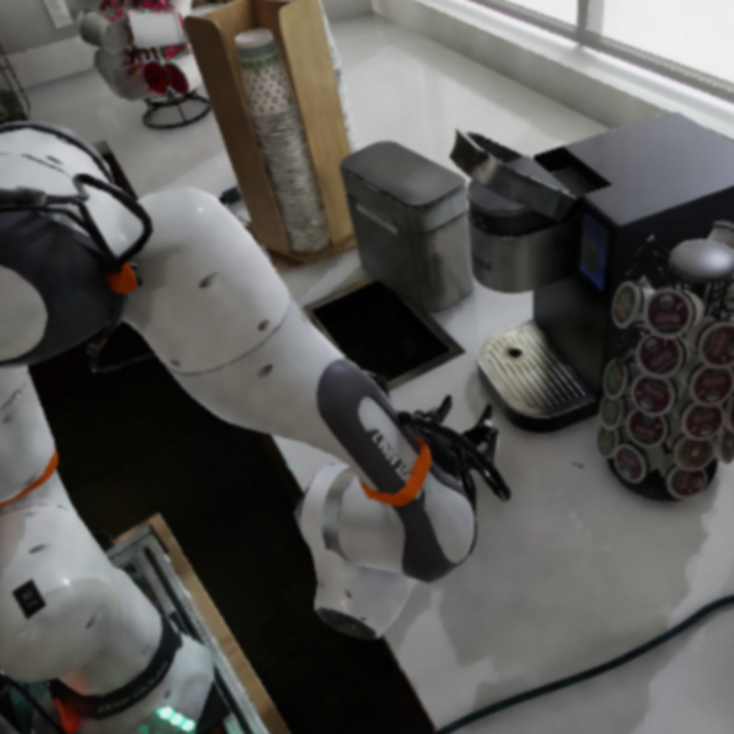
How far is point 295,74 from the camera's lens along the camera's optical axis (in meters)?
1.116

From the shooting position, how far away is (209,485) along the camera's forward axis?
2.132 m

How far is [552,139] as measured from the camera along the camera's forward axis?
1.566 meters

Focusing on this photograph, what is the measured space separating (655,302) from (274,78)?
0.762 m

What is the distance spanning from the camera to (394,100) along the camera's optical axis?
1859 mm

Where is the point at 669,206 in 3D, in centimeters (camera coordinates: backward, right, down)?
(-75.0, 35.3, -18.8)

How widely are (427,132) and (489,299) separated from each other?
69.2cm

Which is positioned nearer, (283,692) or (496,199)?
(496,199)

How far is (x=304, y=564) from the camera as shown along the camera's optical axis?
1.870 meters

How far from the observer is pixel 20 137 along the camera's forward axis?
47.1 centimetres

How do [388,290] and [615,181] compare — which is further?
[388,290]

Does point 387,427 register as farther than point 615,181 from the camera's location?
No

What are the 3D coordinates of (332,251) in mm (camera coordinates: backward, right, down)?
(-1367, -66, -233)

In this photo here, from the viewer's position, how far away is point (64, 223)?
41.6 cm

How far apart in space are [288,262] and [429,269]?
14.13 inches

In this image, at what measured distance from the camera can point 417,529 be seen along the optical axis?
58.8 cm

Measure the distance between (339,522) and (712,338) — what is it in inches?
16.00

